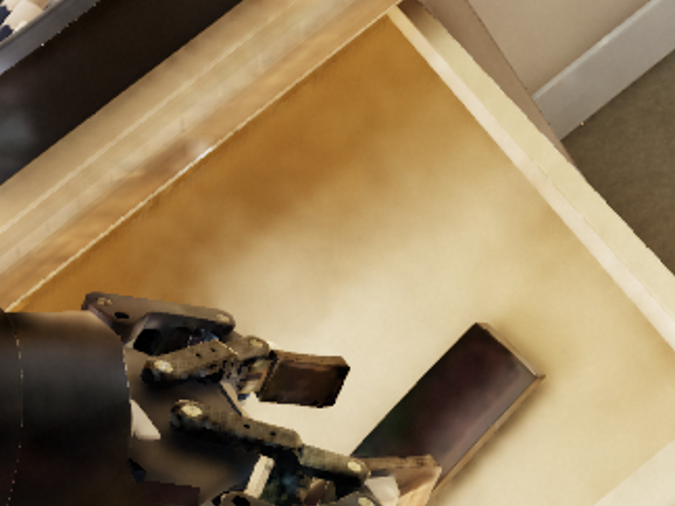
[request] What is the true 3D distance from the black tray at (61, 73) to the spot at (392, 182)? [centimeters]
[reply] Around 19.7 centimetres.
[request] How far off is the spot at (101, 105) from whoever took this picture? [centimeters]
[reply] Around 39.1 centimetres.
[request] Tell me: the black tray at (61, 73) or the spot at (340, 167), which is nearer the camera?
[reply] The black tray at (61, 73).
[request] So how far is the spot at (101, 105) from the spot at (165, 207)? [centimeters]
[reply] Around 22.9 centimetres.
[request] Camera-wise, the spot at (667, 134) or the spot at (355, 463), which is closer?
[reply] The spot at (355, 463).
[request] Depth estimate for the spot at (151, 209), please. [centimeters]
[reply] Around 62.4 centimetres.
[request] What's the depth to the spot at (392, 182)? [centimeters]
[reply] Around 51.6 centimetres.
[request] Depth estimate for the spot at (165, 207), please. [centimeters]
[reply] Around 61.7 centimetres.
